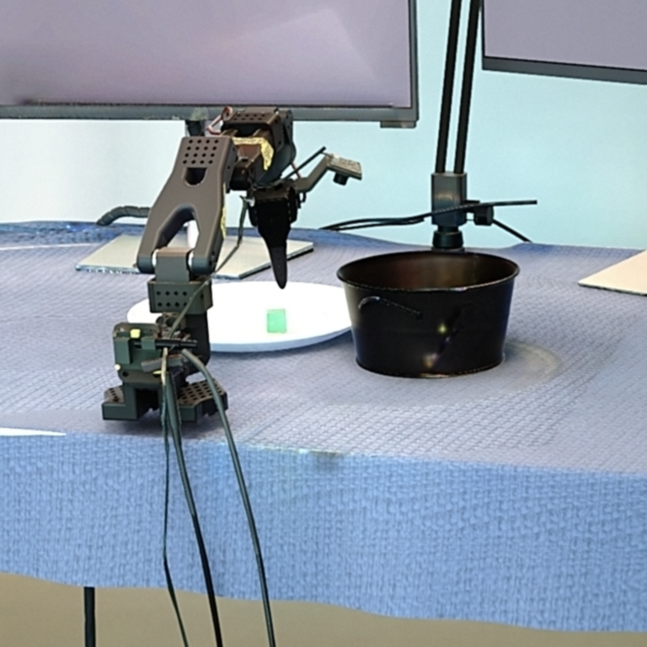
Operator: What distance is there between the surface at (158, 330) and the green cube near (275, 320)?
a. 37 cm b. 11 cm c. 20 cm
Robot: a.
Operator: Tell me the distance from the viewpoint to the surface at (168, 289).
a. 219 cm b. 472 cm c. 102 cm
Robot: a.
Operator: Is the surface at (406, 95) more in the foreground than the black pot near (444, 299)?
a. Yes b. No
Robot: b.
